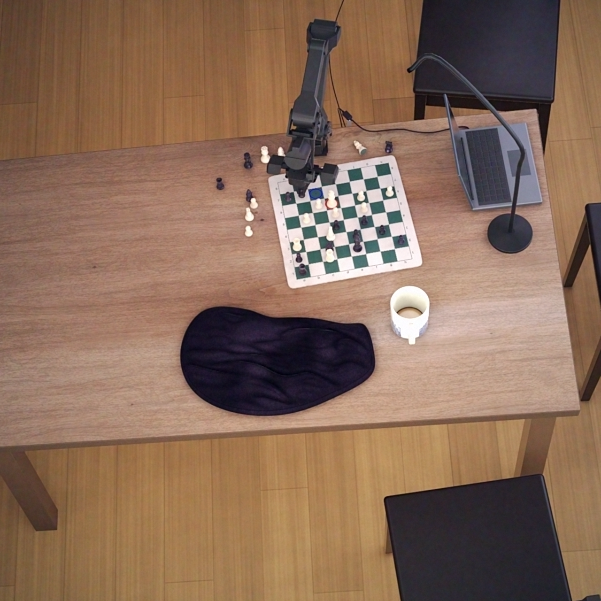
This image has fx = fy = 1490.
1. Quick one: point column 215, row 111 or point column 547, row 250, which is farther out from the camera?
point column 215, row 111
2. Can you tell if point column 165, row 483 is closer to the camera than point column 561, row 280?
nope
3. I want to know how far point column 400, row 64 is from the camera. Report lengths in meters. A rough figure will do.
5.1 metres
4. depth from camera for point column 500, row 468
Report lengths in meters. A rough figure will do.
4.4 metres
